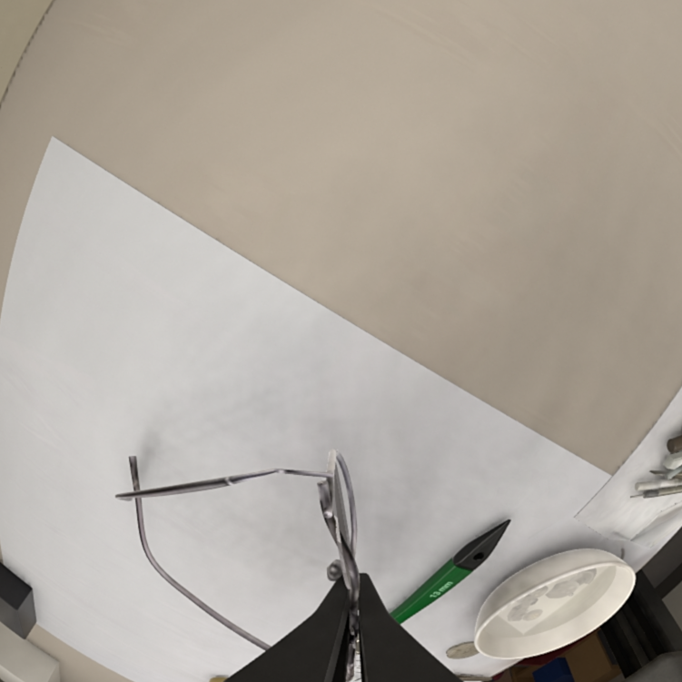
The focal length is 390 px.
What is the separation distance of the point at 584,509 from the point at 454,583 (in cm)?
7.9

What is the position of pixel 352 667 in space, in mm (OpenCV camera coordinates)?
(2, 121, 111)

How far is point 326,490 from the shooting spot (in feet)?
0.281

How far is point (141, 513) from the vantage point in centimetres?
14.0

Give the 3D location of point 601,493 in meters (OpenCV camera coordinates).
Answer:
(0.135, 0.084, 0.165)

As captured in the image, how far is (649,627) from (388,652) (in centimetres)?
70.7

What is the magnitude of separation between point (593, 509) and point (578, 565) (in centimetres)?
3.2

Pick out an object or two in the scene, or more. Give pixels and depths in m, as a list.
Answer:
- black rectangular box (13, 580): 0.233 m
- white dish (518, 623): 0.191 m
- metal eyeglasses (338, 529): 0.087 m

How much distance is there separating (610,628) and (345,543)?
752 mm

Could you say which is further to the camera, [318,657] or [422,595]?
[422,595]

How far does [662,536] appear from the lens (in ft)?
0.576

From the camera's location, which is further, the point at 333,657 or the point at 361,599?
the point at 361,599

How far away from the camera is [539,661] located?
0.862 metres

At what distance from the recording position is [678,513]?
17.1cm

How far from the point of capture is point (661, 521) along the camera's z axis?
6.76 inches

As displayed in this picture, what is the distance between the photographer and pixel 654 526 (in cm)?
17.3

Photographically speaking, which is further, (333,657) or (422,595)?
(422,595)

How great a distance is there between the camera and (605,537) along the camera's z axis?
176 millimetres
